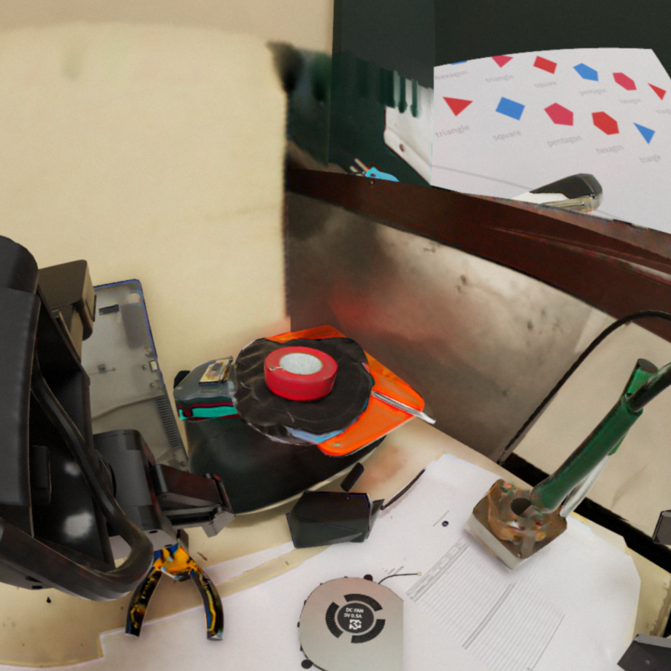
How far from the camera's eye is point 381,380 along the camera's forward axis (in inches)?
14.57

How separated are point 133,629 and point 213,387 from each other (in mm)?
226

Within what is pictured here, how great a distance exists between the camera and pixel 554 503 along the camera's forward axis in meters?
0.223

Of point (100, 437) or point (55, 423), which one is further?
point (100, 437)

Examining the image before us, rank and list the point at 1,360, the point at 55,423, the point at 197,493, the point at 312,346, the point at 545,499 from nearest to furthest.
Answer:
the point at 1,360 < the point at 55,423 < the point at 197,493 < the point at 545,499 < the point at 312,346

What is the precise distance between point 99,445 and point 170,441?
8.31 inches

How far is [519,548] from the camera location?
24.2cm

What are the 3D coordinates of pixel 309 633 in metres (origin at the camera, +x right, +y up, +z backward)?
(-0.017, -0.220, -0.206)

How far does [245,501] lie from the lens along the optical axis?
11.42 inches

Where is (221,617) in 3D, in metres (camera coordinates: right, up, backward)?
(-0.081, -0.208, -0.202)

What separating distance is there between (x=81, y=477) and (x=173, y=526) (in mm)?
85

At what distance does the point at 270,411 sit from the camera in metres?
0.302

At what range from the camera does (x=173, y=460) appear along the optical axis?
1.118ft

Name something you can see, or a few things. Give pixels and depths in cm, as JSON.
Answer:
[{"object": "cooling fan", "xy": [357, 645], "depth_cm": 19.8}, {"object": "black power adapter", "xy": [325, 509], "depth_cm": 30.9}, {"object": "red tape roll", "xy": [311, 369], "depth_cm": 35.7}, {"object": "soldering iron", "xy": [547, 502], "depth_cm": 22.5}]

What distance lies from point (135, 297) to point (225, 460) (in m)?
0.180

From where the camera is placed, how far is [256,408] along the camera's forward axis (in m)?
0.302

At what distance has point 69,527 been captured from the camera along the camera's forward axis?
0.307 ft

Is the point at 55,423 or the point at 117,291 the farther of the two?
the point at 117,291
